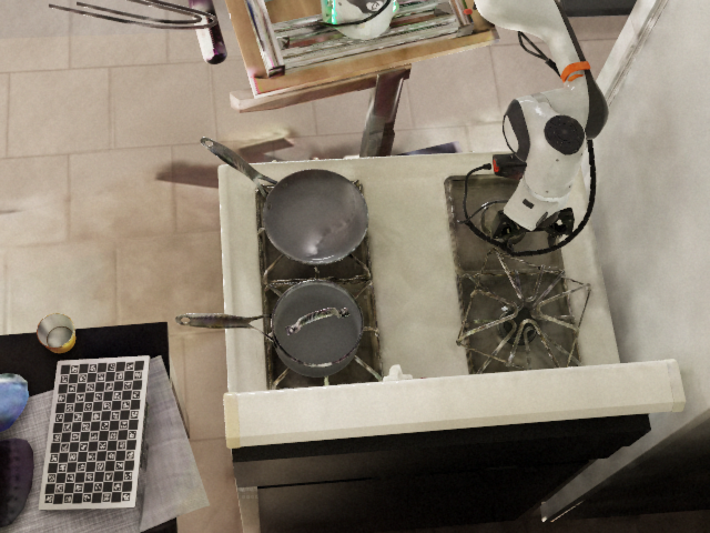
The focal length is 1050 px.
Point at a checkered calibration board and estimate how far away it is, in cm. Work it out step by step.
Position in the image: (100, 400)
Edges: (91, 508), (98, 358)
Size in pixels = √((98 - 91)² + (508 - 358)²) = 150 px
True size ≈ 29.8 cm
Depth = focal length · true size / size in pixels = 1050 · 29.8 / 150 = 208.6 cm
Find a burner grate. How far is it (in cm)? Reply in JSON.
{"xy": [265, 279], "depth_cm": 204.8}
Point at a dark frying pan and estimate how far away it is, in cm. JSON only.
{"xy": [298, 225], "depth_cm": 207.1}
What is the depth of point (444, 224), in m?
2.14
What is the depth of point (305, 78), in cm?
245.9
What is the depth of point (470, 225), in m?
1.99
